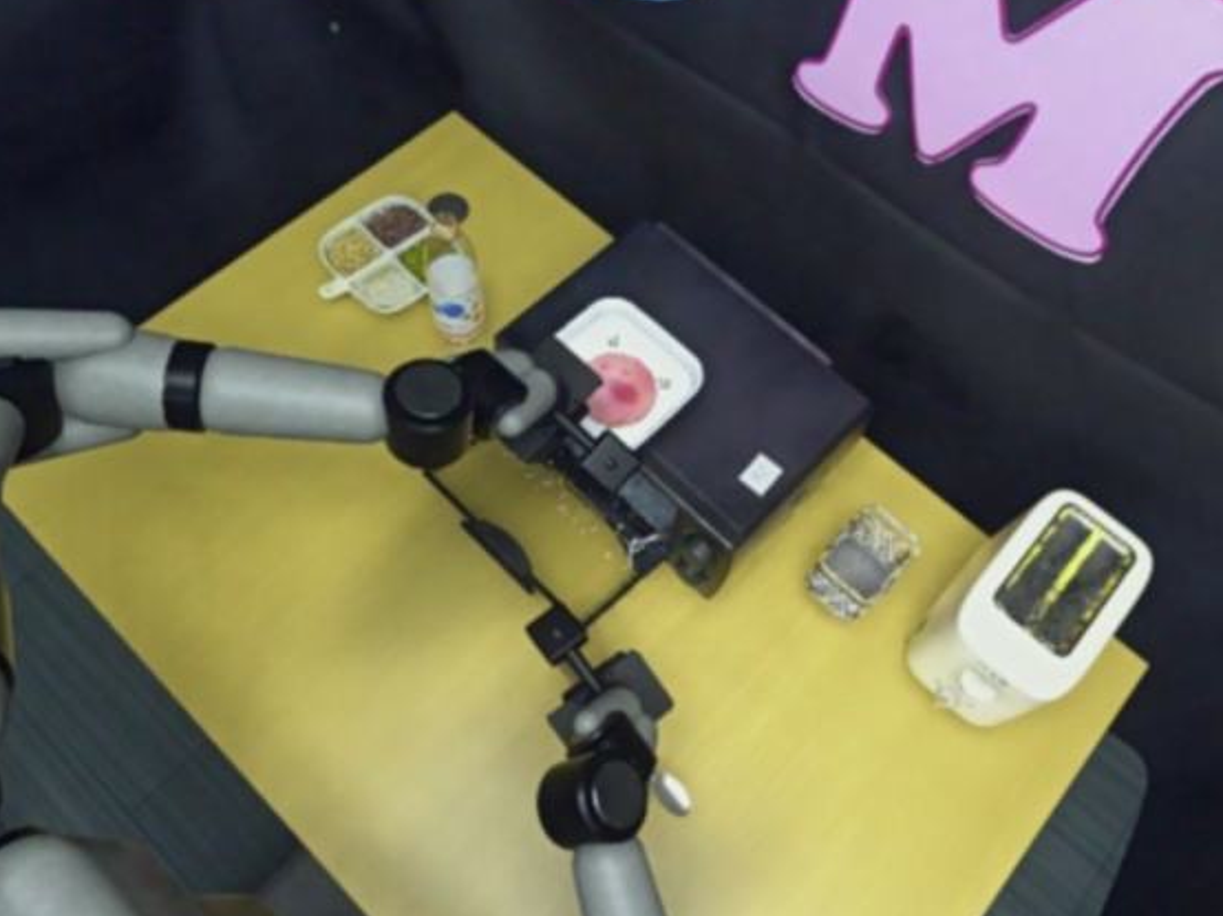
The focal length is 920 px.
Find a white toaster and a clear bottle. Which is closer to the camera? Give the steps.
White toaster: at (1043, 650), depth ≈ 90.7 cm
Clear bottle: at (453, 321), depth ≈ 112.6 cm
Depths: 90.7 < 112.6
Closer to the camera: white toaster
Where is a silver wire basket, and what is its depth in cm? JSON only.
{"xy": [853, 577], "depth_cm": 109.3}
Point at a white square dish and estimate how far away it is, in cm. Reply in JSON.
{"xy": [656, 352], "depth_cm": 96.0}
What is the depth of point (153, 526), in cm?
106.7
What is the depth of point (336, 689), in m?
1.005
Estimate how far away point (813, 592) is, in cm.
106.0
